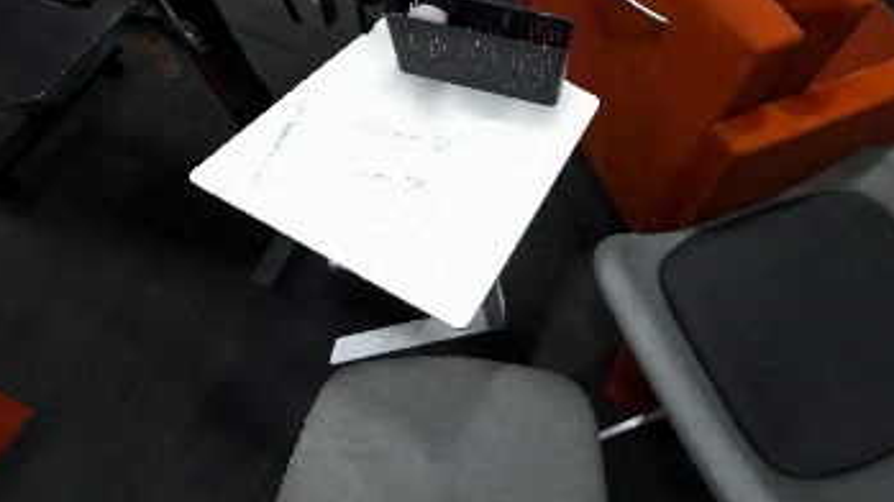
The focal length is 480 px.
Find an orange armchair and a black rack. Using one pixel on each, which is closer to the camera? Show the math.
Orange armchair: pixel (692, 57), depth ≈ 77.4 cm
Black rack: pixel (480, 52), depth ≈ 65.2 cm
Compare the depths: 65.2 < 77.4
Closer to the camera: black rack
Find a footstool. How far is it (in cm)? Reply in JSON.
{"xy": [485, 485], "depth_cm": 71.6}
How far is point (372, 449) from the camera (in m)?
0.741
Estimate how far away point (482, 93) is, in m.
0.722
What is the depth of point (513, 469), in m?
0.726
